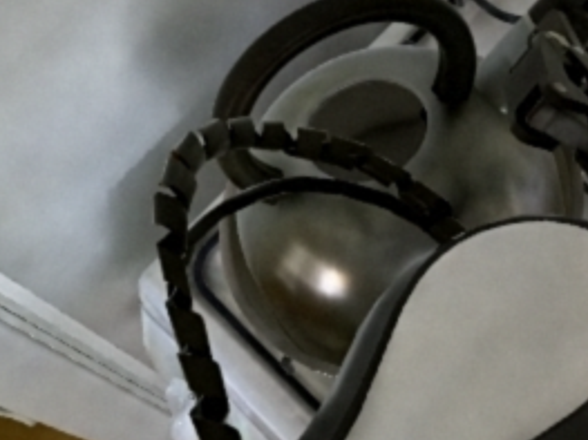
Which is farther away in this picture, pixel <139, 260> or pixel <557, 157>? Answer: Pixel <139, 260>.
Of pixel <106, 253> and pixel <327, 126>, which one is farther from the camera? Answer: Pixel <106, 253>.
From the camera, how far is pixel <23, 159>? In centimetres, please. Answer: Around 82.1 centimeters.
How much distance separates the camera from pixel <141, 177>? In centimetres, please. Answer: Around 96.4 centimeters.
What's the range from the camera to pixel <146, 318>? In centimetres, please. Answer: Around 89.6 centimeters.
